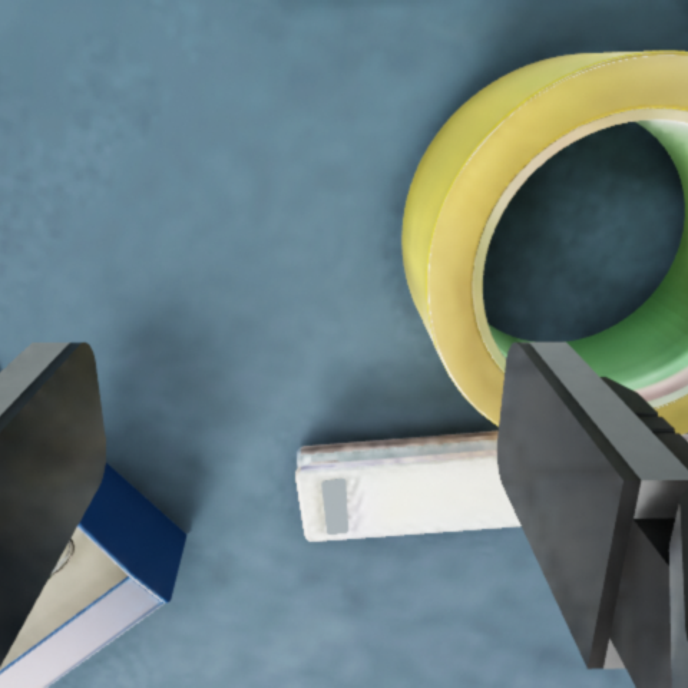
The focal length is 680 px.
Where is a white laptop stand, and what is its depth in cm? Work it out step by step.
Position in the image: (343, 490)
Endpoints: (402, 438), (410, 534)
Apparent span = √((410 - 402)² + (534 - 438)²) = 96 px
Physical span ≈ 3.4 cm
Depth = focal length · physical span / apparent span = 680 · 3.4 / 96 = 24.1 cm
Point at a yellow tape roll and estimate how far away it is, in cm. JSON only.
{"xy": [466, 175], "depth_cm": 16.7}
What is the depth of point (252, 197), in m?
0.21
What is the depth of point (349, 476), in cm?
23.5
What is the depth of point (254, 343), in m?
0.23
